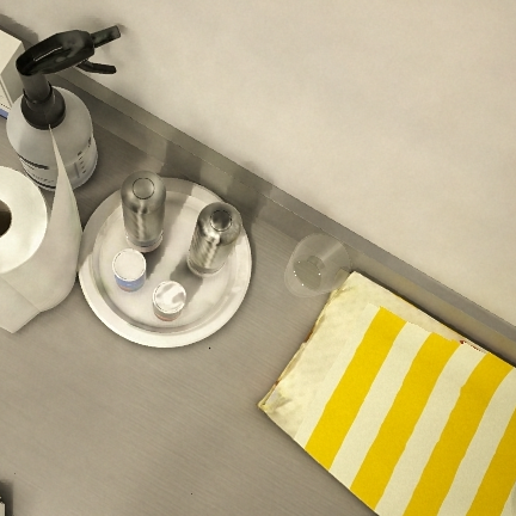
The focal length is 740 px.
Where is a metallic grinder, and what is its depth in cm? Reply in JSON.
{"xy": [148, 190], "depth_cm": 79.6}
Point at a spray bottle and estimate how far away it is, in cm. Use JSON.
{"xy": [56, 54], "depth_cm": 72.8}
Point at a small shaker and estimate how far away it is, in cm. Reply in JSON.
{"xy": [174, 299], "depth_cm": 90.8}
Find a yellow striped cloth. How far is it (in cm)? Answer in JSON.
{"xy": [385, 400], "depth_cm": 99.8}
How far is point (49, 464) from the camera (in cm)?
93.9
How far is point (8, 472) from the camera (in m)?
0.93
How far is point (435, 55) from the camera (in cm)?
53.9
